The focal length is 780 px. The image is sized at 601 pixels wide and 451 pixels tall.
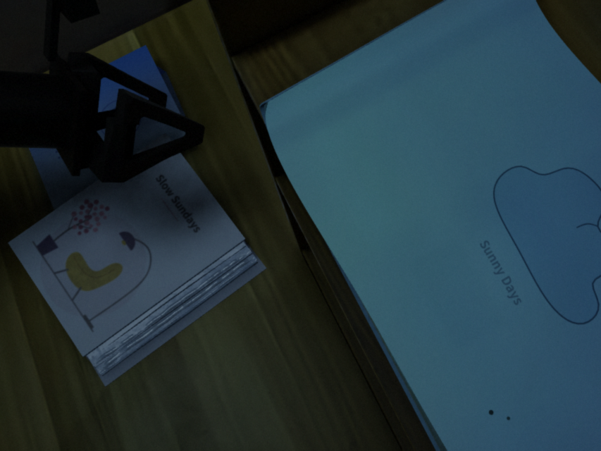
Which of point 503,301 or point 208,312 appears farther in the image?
point 208,312

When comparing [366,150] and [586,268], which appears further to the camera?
[366,150]

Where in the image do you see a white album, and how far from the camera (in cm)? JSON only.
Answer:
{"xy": [140, 297], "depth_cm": 71.2}

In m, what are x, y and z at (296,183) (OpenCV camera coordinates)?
(-0.002, -0.020, 0.372)

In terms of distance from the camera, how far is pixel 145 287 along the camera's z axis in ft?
2.343

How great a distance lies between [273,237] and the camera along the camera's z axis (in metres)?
0.739

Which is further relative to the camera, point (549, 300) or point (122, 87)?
point (122, 87)

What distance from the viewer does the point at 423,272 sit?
1.131 feet

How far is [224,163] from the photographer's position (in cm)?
77.8

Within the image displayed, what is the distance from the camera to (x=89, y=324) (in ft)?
2.319

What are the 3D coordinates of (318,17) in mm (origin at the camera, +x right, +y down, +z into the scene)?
(10, -115, 430)

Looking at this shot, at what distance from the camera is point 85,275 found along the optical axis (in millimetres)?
719

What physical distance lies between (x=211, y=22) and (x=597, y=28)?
1.737 feet

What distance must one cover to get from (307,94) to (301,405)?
364 mm

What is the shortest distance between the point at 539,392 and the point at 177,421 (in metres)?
0.430

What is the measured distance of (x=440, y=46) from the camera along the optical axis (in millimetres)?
383

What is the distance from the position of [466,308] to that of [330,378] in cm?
35.9

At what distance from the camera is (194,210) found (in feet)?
2.402
